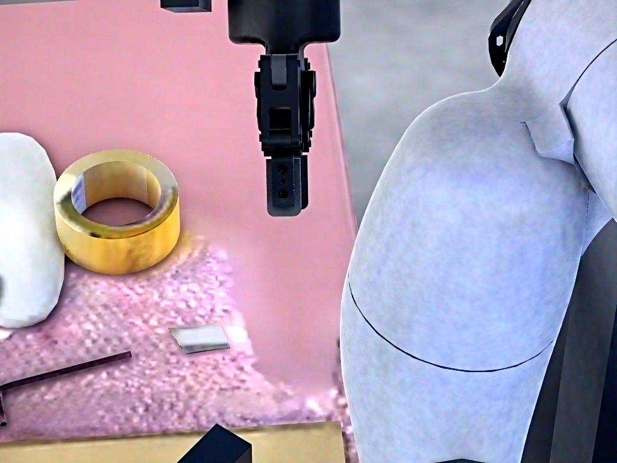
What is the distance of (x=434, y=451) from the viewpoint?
1137 millimetres

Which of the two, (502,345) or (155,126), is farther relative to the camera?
(155,126)

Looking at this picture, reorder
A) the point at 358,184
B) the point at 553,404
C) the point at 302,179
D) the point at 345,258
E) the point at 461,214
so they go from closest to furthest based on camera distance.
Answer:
the point at 461,214, the point at 302,179, the point at 345,258, the point at 553,404, the point at 358,184

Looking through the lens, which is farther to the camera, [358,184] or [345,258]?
[358,184]

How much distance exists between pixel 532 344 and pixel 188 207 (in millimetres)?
939

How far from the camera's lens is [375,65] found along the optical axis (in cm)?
316.7

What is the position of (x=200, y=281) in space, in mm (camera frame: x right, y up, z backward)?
(-92, -42, -1968)

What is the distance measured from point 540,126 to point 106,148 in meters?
1.04

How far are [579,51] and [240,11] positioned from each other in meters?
0.49

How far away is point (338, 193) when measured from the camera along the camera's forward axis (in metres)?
2.04

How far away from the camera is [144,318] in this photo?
193.9cm

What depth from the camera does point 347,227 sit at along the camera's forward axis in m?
2.01

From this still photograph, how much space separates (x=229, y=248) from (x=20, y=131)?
23.9cm

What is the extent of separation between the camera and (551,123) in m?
1.07

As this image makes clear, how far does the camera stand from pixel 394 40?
126.07 inches

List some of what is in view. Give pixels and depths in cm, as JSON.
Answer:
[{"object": "yellow tape roll", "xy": [105, 170], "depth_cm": 200.7}, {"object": "small grey rectangle", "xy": [211, 336], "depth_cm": 192.2}]

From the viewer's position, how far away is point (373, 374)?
1.14m

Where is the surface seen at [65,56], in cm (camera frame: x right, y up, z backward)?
(-22.6, 16.3, -215.9)
